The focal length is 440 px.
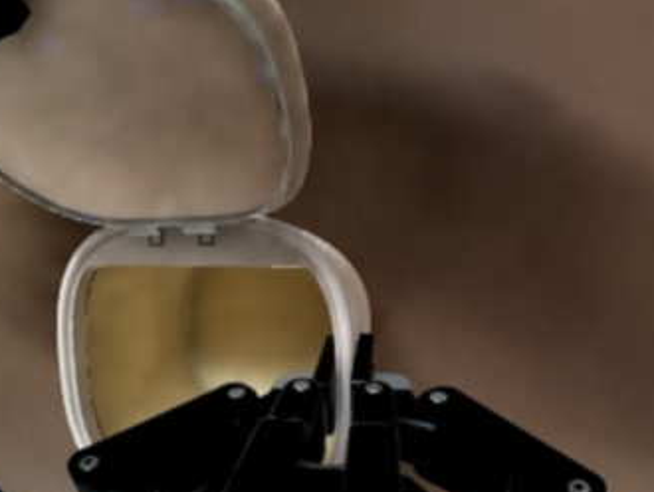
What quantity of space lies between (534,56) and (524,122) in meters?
0.07

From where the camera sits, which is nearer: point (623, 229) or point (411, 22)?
point (623, 229)

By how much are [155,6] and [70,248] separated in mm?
378

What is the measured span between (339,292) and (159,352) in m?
0.15

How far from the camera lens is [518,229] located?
12.47 inches

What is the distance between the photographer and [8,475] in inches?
14.79

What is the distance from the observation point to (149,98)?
91mm

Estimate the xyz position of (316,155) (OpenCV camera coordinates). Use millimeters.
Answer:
(-9, -72, 344)

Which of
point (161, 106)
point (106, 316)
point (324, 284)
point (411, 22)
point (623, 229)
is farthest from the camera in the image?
point (411, 22)

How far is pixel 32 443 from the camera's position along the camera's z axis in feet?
1.22

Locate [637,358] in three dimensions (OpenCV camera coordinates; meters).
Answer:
(0.257, 0.088, 0.292)

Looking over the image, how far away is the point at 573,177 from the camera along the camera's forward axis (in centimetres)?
31.3

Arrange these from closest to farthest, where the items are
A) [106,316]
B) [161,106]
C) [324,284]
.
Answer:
[161,106] < [324,284] < [106,316]

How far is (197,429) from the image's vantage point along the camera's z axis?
0.351ft

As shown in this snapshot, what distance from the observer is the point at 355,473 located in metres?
0.08

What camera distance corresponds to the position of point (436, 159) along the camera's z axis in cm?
33.0

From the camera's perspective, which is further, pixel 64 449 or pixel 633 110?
pixel 64 449

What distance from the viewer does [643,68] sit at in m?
0.31

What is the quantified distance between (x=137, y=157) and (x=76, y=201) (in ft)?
0.14

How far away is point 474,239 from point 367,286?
90mm

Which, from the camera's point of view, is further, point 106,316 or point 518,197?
point 518,197

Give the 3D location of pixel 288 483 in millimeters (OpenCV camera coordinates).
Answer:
(-9, 50, 83)

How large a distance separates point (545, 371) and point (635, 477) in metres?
0.15
